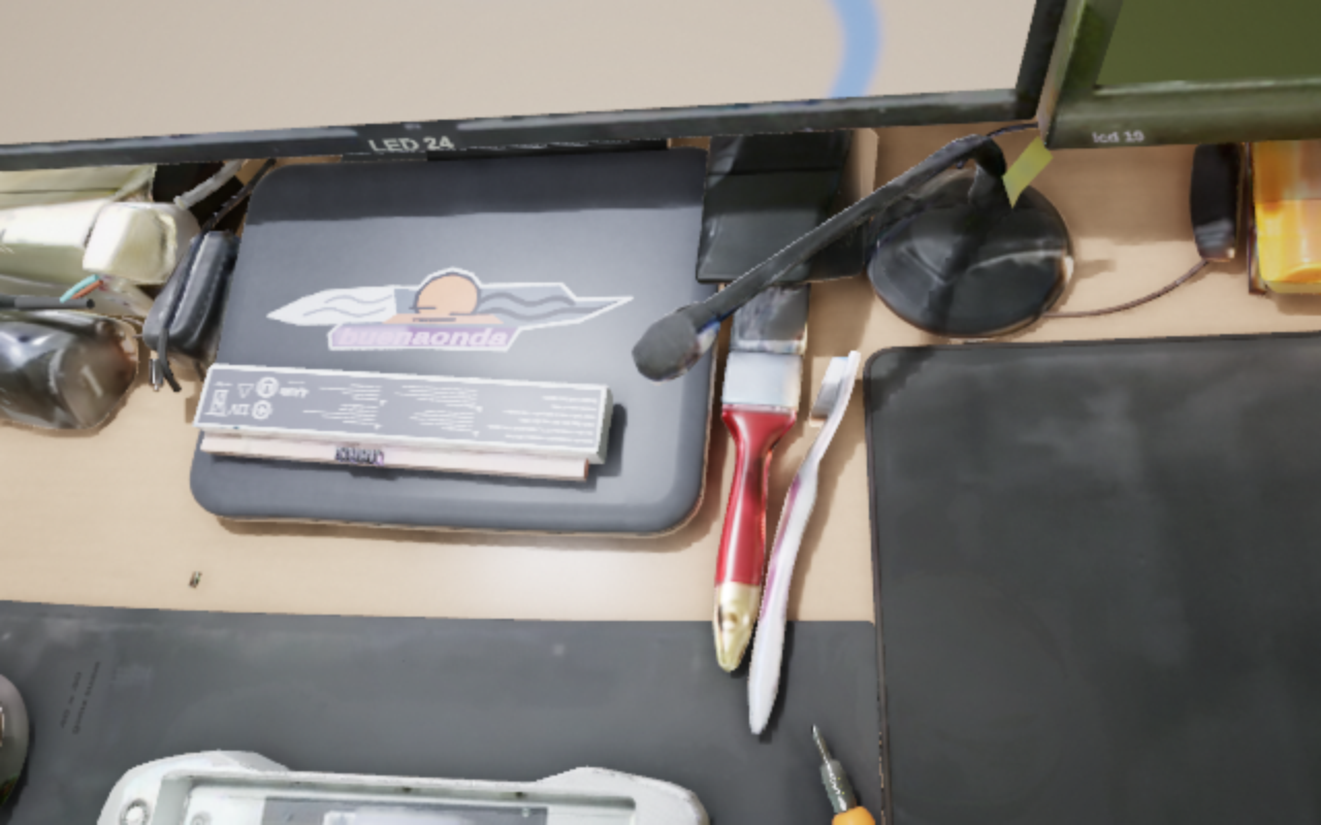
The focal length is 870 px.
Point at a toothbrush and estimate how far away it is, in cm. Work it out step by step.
Pixel: (834, 390)
Opposite edges: (750, 719), (840, 357)
Apparent size = √((840 - 750)² + (719 - 357)²) = 373 px
True size ≈ 16.9 cm
Distance = focal length × true size / apparent size = 870 × 16.9 / 373 = 39.4 cm
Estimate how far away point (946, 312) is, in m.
0.423
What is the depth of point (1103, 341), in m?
0.418
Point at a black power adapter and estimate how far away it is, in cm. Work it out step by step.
Pixel: (199, 302)
Opposite edges: (187, 368), (217, 233)
Apparent size = √((217 - 187)² + (368 - 233)²) = 138 px
True size ≈ 7.6 cm
Distance = focal length × true size / apparent size = 870 × 7.6 / 138 = 47.9 cm
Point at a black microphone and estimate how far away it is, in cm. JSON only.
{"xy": [940, 246], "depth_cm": 42.3}
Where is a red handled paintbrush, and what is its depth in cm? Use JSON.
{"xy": [770, 374], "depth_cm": 42.5}
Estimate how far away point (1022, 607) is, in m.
0.378
